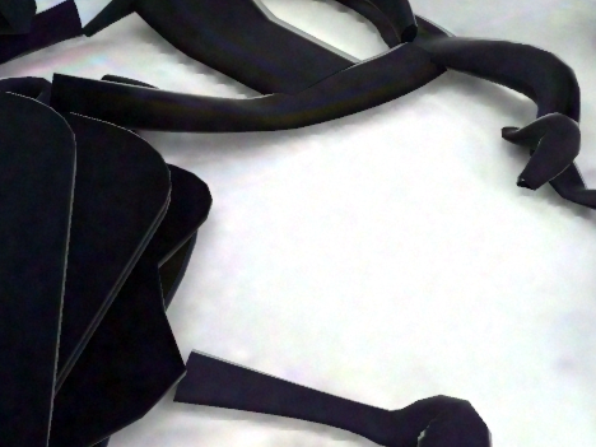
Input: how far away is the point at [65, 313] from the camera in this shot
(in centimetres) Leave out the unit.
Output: 19
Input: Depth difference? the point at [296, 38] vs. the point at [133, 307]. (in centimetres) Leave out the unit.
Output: 9
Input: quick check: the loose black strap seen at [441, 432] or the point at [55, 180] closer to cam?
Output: loose black strap seen at [441, 432]
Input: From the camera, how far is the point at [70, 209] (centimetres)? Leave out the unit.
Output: 20
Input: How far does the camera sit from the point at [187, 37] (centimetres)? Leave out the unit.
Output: 28
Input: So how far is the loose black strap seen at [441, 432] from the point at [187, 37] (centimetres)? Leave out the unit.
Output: 15
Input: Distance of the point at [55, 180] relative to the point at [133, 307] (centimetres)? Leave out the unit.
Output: 3
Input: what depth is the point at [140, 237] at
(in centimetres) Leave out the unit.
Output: 20
